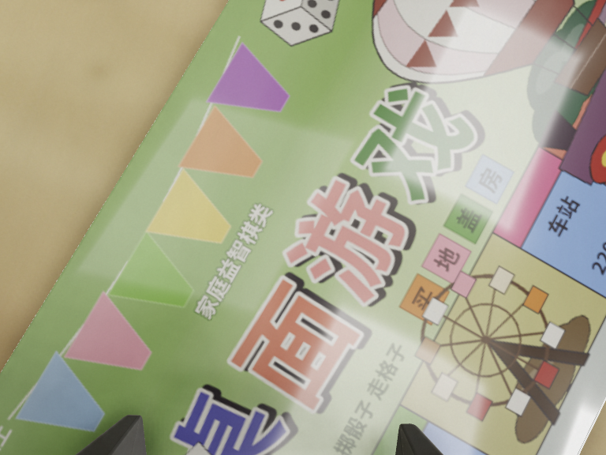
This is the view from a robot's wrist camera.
(1) For alignment with the surface at x=222, y=59, is a left correction of the hand required? Reply YES or NO.
Solution: YES
(2) Could you tell me the side and height adjustment to line the gripper up with the surface at x=473, y=378? I need it in meters.
Solution: right 0.043, up 0.006
(3) What three-part shift, in the hand's frame, reaches the surface at x=106, y=2? I need it in meters.
Solution: left 0.049, up 0.078, forward 0.082
(4) Estimate how much forward motion is left before the fingertips come level with the surface at x=222, y=59. I need it in meters. Leave out the unit.
Solution: 0.049
